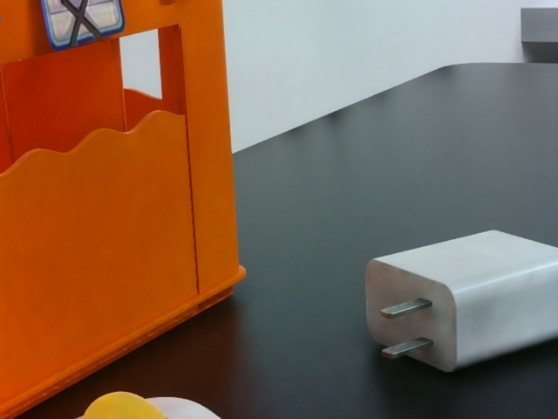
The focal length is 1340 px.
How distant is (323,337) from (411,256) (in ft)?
0.14

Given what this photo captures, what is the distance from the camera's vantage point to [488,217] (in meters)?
0.57

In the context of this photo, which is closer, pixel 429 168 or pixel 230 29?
pixel 429 168

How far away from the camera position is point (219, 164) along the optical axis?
46.5 centimetres

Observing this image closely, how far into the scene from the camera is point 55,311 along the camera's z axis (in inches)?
15.41

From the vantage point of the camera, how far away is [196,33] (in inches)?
17.57

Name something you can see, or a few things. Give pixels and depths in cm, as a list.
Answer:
- white charger plug [408,298]: 40.8 cm

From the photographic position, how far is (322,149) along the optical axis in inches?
28.80

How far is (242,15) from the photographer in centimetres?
73.7

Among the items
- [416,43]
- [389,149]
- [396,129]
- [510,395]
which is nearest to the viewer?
[510,395]

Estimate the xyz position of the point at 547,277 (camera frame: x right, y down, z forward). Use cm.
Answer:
(8.2, 2.1, 40.7)

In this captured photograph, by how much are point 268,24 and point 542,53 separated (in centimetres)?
52.4

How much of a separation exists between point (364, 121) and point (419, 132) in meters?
0.05

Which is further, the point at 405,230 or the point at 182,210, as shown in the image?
the point at 405,230

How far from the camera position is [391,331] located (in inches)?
16.51

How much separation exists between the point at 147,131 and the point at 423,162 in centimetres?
28.4

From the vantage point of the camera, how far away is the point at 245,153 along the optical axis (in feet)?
2.41

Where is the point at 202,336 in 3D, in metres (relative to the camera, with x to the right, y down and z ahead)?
(-0.025, 0.042, 0.445)
